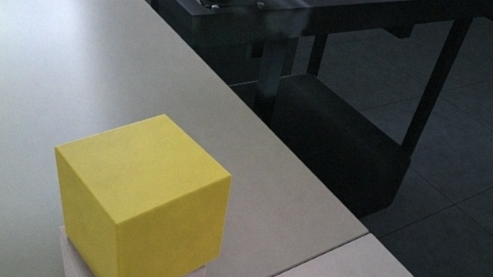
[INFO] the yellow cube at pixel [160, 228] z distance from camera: 20.7 cm.
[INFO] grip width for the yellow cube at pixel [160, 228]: 8.7 cm.
